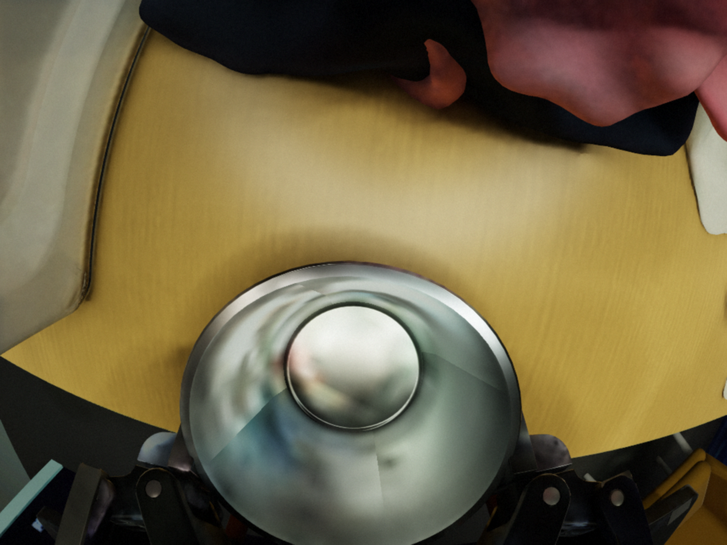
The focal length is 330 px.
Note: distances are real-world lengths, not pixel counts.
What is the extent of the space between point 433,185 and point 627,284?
10.7 centimetres

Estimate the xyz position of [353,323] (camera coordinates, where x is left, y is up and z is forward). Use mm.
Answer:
(3, -18, 119)

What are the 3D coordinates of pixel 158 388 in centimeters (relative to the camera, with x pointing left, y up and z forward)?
(10.0, -5.7, 13.3)

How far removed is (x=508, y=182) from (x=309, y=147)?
0.075 meters

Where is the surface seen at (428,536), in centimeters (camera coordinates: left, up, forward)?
(-1.7, -6.9, 6.5)

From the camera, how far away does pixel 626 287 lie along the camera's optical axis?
0.402ft

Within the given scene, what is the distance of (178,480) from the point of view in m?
0.061

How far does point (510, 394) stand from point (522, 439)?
0.64 inches

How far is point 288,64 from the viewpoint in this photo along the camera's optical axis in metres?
0.092

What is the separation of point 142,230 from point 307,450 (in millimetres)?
110

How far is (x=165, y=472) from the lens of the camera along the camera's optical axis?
0.058m

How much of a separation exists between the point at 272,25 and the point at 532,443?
0.143 m

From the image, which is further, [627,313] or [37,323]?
[627,313]

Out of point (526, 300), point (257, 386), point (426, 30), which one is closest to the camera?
point (426, 30)

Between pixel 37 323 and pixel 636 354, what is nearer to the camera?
pixel 37 323

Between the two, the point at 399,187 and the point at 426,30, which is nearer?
the point at 426,30

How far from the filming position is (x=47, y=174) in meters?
0.077

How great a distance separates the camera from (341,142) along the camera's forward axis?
0.111m

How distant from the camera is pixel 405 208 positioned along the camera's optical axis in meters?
0.116

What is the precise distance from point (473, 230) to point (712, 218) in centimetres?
16.2

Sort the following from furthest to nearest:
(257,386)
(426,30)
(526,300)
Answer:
(526,300) > (257,386) > (426,30)

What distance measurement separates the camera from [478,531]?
1.136m

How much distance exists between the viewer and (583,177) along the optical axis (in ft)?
0.368
